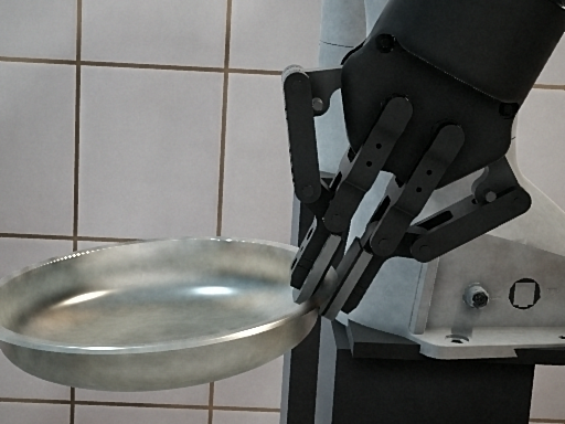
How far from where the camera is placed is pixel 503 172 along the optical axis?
0.593 m

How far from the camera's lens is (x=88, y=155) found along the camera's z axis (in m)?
1.828

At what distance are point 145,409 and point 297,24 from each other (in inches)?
23.94

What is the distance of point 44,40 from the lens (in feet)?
5.860

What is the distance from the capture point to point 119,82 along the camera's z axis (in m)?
1.804

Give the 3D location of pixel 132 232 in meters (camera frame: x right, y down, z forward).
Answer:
(-0.213, 0.029, 1.858)

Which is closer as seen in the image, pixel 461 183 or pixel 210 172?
pixel 461 183

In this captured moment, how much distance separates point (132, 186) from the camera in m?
1.841

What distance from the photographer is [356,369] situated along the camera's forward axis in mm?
909

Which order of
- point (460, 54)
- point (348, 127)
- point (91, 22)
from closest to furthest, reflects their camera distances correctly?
point (460, 54) < point (348, 127) < point (91, 22)

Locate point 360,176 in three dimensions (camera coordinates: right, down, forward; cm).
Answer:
(3.4, -1.6, 57.8)

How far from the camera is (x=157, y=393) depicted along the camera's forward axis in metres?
1.921

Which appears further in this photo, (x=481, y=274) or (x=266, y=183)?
(x=266, y=183)

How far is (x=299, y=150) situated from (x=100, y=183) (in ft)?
4.224

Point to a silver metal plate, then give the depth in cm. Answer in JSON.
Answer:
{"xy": [56, 329], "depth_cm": 63.8}

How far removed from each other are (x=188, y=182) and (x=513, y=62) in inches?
51.68

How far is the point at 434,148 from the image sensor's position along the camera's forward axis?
57.3 centimetres

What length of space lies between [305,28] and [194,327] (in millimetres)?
1205
